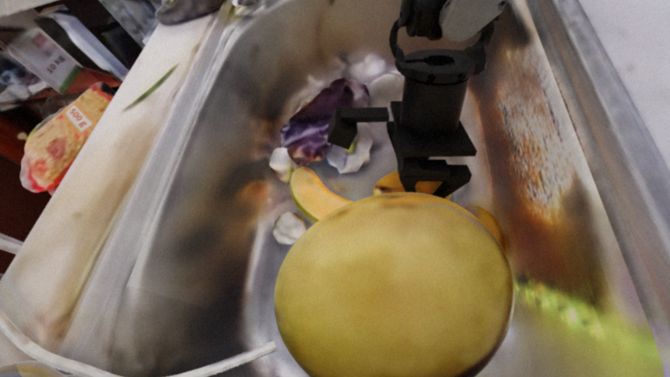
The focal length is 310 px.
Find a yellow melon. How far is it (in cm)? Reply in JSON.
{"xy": [420, 304], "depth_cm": 21.5}
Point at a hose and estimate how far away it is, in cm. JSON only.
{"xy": [30, 348], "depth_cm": 20.2}
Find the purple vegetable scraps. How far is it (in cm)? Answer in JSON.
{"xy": [302, 135], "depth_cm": 46.1}
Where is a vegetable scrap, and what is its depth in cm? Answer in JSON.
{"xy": [278, 158], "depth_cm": 44.7}
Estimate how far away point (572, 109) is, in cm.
20.7
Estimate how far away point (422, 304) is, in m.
0.21
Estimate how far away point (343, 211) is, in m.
0.28
